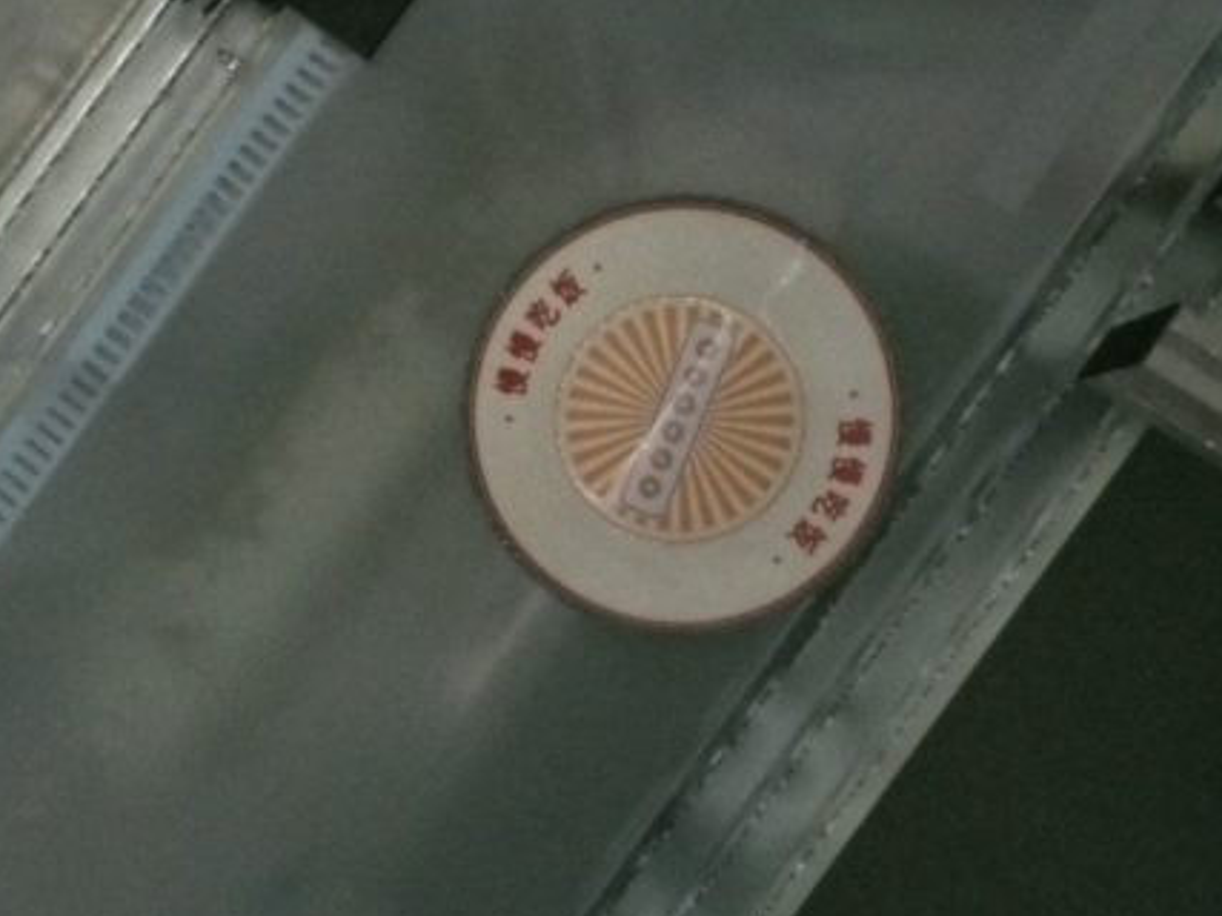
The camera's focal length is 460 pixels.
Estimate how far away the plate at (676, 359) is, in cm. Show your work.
Actual size: about 19.8 cm
Edges: (461, 415), (907, 415)
Size in the image = 907 - 461 = 446 px
Depth = focal length * actual size / size in the image = 460 * 19.8 / 446 = 20.4 cm
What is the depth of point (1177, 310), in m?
0.192
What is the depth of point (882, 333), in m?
0.202
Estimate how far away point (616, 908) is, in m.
0.226
